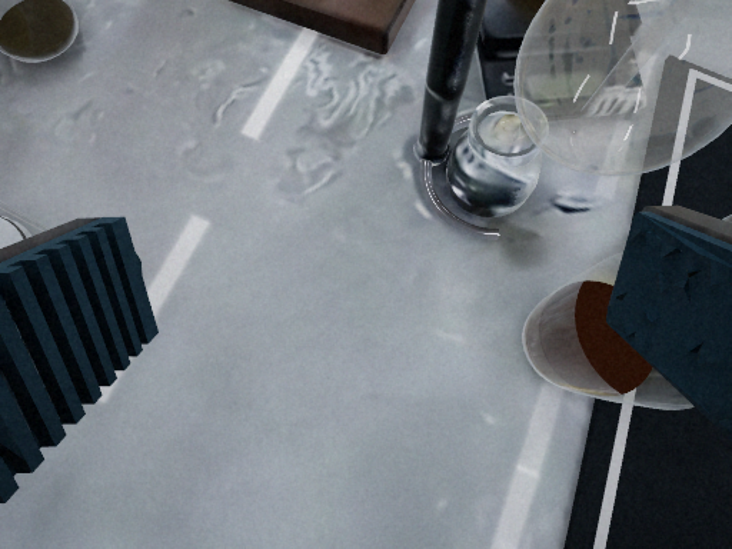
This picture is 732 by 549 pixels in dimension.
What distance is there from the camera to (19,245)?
55 mm

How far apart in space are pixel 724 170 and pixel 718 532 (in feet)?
0.820

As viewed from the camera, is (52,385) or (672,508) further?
(672,508)

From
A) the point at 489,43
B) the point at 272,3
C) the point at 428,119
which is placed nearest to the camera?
the point at 428,119

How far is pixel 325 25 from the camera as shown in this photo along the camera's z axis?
13.02 inches

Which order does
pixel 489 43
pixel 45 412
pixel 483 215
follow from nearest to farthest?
pixel 45 412 < pixel 483 215 < pixel 489 43

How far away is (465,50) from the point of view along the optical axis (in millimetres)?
201

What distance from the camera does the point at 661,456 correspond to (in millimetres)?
243

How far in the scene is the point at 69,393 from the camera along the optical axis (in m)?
0.055

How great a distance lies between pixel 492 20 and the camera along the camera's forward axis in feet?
1.012

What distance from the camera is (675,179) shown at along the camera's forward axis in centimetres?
29.2

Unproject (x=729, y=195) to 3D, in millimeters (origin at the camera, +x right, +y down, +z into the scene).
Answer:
(272, -59, 288)

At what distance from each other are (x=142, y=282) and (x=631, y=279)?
0.290 ft

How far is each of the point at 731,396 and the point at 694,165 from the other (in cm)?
33.6

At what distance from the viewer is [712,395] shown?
0.051m

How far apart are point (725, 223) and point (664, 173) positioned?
0.303 m

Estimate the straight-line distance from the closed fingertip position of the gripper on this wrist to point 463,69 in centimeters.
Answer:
19.0

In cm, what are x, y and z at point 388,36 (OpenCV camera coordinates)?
(1.8, -19.7, 31.8)

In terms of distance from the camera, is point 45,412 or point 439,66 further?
point 439,66

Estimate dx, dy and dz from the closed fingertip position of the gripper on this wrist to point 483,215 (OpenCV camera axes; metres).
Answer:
(0.086, -0.044, 0.214)

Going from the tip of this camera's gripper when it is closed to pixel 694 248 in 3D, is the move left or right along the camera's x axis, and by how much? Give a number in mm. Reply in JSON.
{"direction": "right", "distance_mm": 44}

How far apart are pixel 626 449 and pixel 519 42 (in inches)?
12.07

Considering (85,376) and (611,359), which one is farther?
(611,359)

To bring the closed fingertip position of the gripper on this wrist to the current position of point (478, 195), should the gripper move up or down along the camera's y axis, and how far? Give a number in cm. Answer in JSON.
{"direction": "up", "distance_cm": 5.5}

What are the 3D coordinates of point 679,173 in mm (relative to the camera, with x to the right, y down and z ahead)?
(239, -77, 294)

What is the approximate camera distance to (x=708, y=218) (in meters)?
0.059
